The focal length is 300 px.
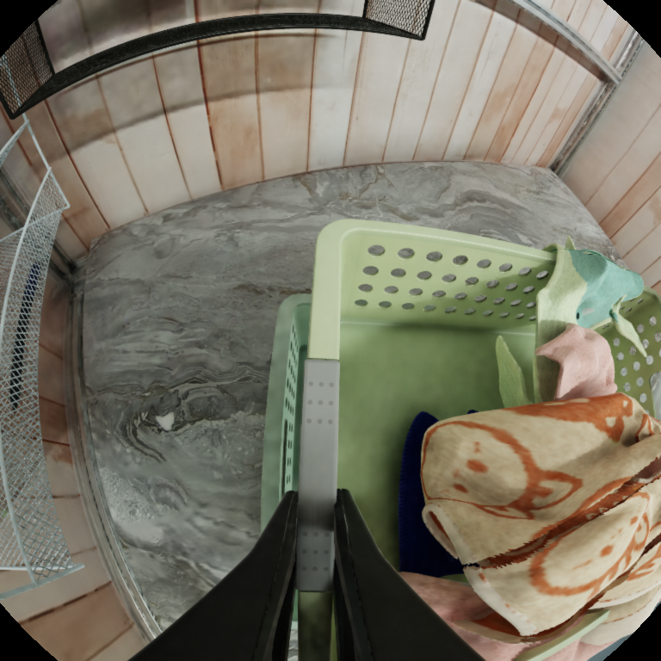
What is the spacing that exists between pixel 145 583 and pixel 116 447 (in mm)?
151

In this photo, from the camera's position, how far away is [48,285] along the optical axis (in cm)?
29.2

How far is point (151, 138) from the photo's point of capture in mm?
265

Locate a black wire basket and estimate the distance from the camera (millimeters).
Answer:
(179,35), 118 millimeters

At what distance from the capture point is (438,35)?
0.254 m

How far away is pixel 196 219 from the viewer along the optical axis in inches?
14.23

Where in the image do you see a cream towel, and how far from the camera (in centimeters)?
(500, 487), 7.6 centimeters

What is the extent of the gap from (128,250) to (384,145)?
0.433 meters

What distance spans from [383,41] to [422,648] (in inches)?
19.59

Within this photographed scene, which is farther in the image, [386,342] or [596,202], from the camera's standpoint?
[596,202]

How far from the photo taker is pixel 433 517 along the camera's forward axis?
0.286 feet

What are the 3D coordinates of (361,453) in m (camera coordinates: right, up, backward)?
(0.018, -0.071, -0.160)

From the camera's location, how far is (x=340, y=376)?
179 millimetres

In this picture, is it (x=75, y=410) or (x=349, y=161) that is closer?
(x=75, y=410)

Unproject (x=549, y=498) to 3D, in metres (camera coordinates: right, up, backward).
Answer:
(0.070, -0.054, -0.065)

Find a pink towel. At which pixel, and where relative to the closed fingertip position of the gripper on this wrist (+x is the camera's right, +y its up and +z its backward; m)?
[596,362], offset (0.116, 0.045, 0.001)

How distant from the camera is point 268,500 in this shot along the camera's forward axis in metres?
0.167

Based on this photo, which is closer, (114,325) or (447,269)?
(447,269)

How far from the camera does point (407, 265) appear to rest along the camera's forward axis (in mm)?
143

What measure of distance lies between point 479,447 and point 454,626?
87 mm
